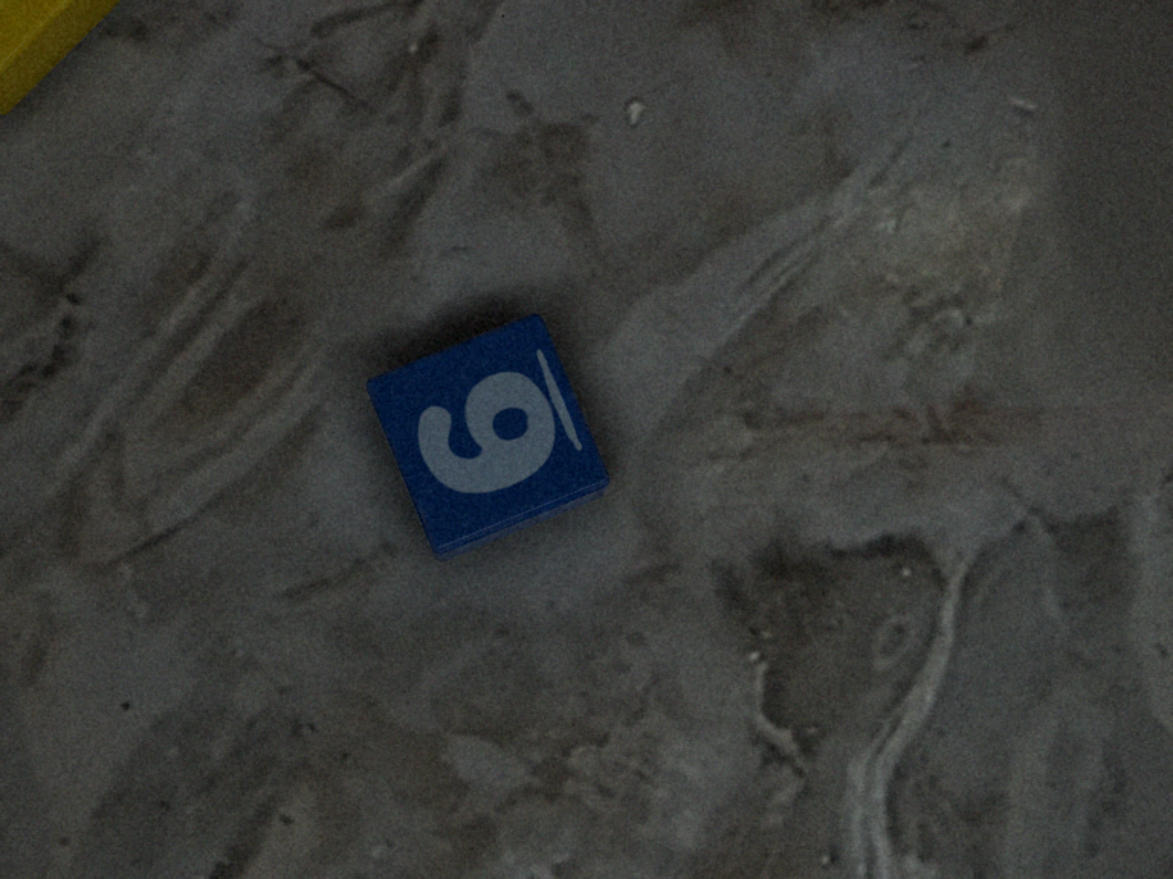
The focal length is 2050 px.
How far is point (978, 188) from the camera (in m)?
0.32
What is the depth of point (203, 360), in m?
0.31
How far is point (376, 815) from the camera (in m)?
0.30
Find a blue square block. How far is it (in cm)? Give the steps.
Position in the image: (509, 406)
Edges: (451, 344), (526, 527)
Span in pixels = √((526 − 451)² + (527 − 344)²) = 198 px
True span ≈ 2.9 cm
Depth = focal length × true span / span in pixels = 2050 × 2.9 / 198 = 30.0 cm
